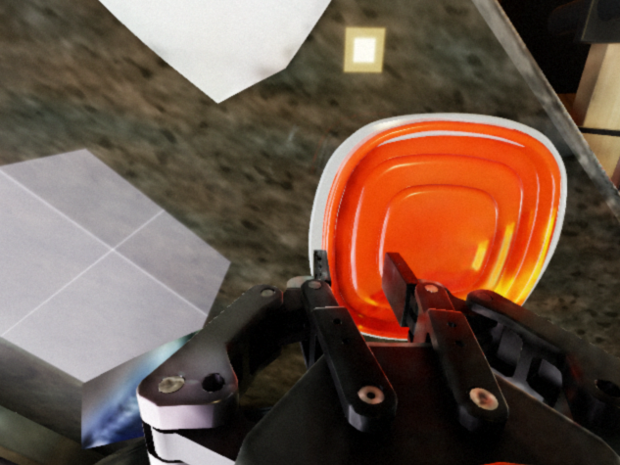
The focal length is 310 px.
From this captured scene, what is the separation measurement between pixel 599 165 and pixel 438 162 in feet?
0.715

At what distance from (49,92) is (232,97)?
5.73 inches

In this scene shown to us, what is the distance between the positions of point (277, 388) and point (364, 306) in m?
0.210

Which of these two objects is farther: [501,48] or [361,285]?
[501,48]

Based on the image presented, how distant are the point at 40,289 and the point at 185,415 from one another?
34.6cm

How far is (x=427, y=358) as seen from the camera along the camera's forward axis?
9.1cm

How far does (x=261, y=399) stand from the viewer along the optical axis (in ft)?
1.266

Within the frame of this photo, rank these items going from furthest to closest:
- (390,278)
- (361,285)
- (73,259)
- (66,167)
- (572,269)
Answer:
(572,269), (73,259), (66,167), (361,285), (390,278)

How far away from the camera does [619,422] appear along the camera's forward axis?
0.250 feet

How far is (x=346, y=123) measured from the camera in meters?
0.270

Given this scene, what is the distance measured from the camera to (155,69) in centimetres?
25.0

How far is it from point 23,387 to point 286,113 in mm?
431

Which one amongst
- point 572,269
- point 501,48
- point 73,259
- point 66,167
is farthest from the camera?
point 572,269

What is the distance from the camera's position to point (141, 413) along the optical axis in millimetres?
75

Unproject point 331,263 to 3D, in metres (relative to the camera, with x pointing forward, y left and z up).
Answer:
(0.213, -0.015, -0.021)

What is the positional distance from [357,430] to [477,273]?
186mm

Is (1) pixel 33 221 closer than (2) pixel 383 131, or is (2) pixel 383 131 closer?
(2) pixel 383 131

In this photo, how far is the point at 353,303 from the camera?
23.7 centimetres

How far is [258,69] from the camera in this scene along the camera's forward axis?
25.0cm

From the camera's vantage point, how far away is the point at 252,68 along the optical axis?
0.819ft

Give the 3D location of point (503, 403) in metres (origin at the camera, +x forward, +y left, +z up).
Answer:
(0.070, -0.043, -0.038)

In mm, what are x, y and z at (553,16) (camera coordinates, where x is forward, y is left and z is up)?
(385, -299, 265)

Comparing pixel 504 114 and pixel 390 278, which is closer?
pixel 390 278
